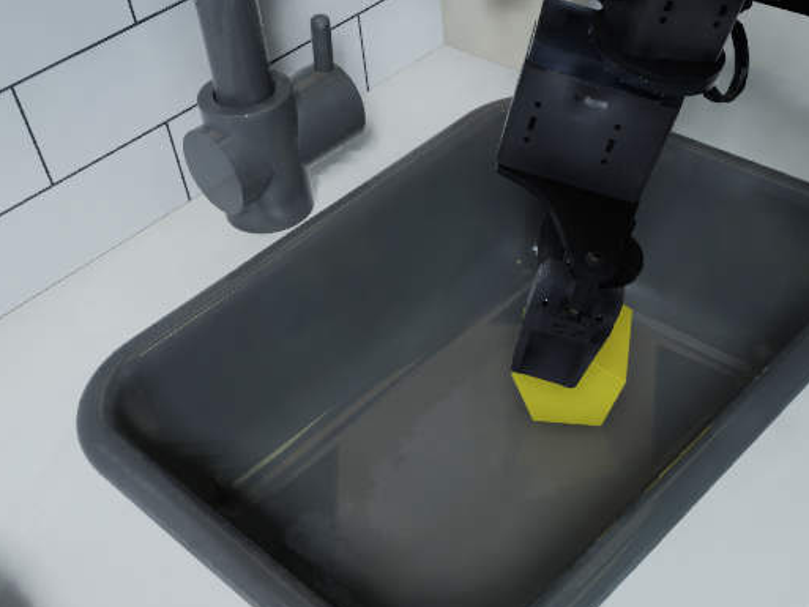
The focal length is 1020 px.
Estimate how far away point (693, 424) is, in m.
0.378
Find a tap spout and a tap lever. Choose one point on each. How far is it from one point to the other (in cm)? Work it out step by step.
Tap spout: pixel (246, 52), depth ~ 33.6 cm
Tap lever: pixel (320, 62), depth ~ 37.0 cm
Gap in the image plane ~ 2.3 cm
Depth gap = 37.0 - 33.6 = 3.4 cm
Straight-line distance = sqrt(gap in the image plane**2 + depth gap**2) = sqrt(2.3**2 + 3.4**2) = 4.1 cm
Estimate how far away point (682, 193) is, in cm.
39.0
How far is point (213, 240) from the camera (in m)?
0.382
